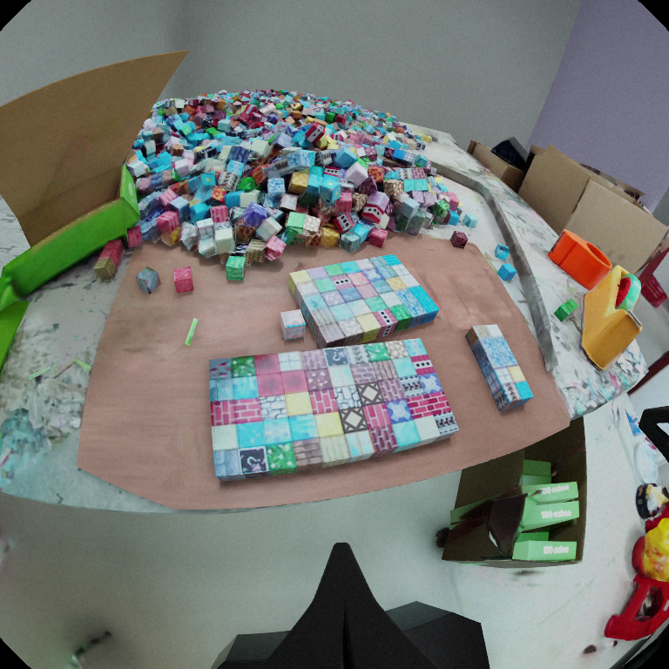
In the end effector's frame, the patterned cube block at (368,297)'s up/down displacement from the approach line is 59 mm up.
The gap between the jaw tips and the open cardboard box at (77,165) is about 423 mm.
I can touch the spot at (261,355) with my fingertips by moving 65 mm left, 17 mm up and 182 mm forward.
